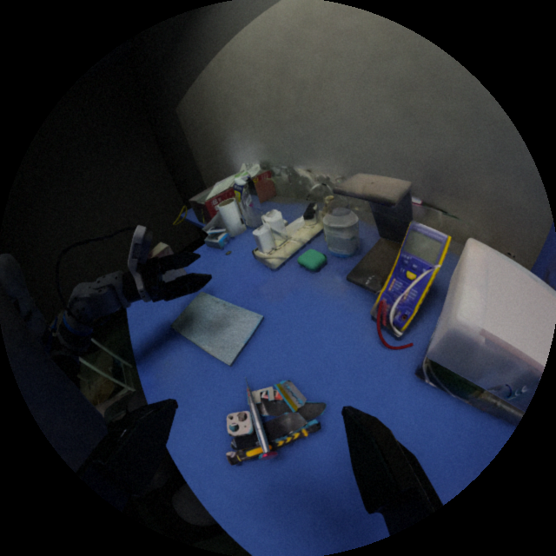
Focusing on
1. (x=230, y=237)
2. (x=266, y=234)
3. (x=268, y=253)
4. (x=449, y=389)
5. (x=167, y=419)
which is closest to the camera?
(x=167, y=419)

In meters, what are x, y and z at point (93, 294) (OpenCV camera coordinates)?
(-0.268, 0.023, 0.191)

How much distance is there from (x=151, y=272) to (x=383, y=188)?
12.45 inches

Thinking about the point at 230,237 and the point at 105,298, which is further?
the point at 230,237

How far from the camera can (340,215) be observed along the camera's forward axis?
0.32m

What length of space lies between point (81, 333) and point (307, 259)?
430 mm

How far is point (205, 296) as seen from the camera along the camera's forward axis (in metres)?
0.39

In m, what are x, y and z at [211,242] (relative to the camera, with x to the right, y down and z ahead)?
(-0.190, -0.101, 0.527)

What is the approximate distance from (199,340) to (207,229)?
365 millimetres

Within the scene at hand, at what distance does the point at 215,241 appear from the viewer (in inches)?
20.23

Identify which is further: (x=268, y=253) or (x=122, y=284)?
(x=268, y=253)

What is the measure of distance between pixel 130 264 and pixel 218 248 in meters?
0.32

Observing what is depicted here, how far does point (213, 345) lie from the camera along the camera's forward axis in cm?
29.2

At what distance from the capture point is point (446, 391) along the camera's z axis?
0.14 metres

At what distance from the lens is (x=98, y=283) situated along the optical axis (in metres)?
0.20

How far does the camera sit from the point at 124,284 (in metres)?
0.22

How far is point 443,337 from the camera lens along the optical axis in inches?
4.96
